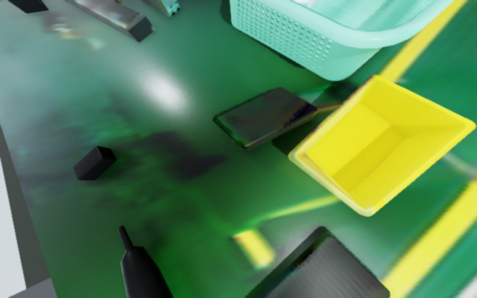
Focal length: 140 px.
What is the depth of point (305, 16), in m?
0.156
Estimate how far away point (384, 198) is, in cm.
14.1
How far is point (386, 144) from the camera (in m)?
0.196
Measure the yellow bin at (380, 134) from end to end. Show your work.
Physical size ≈ 14.8 cm
Opposite edges: (329, 190), (426, 98)
Size in the image = √((426 - 329)² + (190 - 98)²) = 134 px
